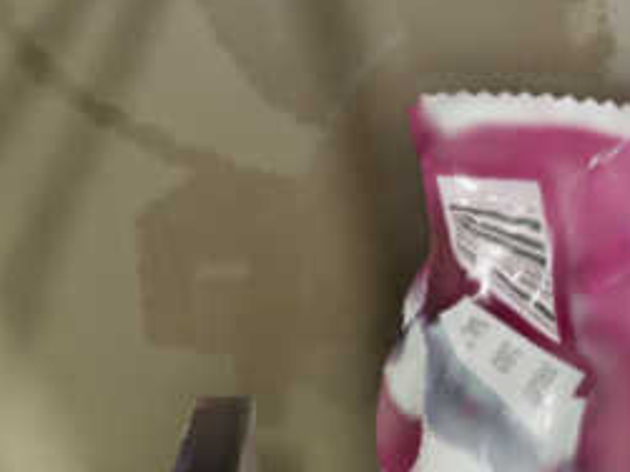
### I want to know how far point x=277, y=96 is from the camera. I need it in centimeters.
16.5

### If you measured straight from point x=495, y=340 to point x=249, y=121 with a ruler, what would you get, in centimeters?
4.4

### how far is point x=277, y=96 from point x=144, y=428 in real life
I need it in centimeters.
5.2

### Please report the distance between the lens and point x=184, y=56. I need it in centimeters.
16.4

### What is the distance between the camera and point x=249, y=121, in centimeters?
16.6

